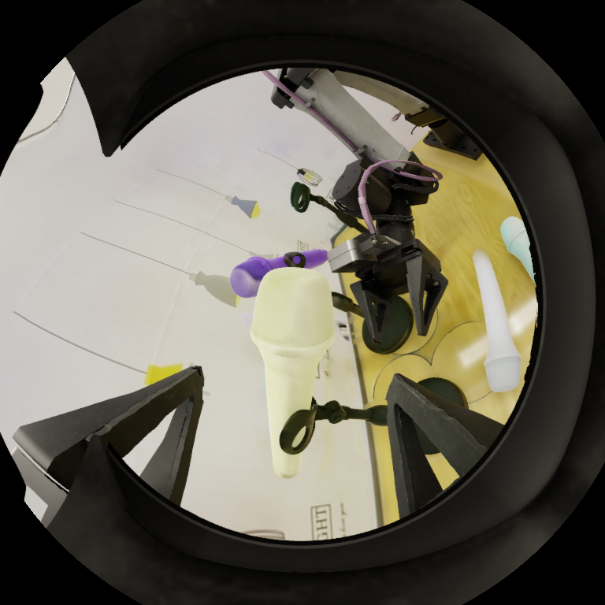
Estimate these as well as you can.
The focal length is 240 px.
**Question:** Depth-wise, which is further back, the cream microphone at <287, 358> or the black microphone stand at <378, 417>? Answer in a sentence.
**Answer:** Between the black microphone stand at <378, 417> and the cream microphone at <287, 358>, the one that lies farther from the camera is the black microphone stand.

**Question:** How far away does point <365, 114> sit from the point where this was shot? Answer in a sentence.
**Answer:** In camera coordinates, point <365, 114> has a depth of 24.2 cm.

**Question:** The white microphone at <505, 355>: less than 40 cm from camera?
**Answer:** Yes.

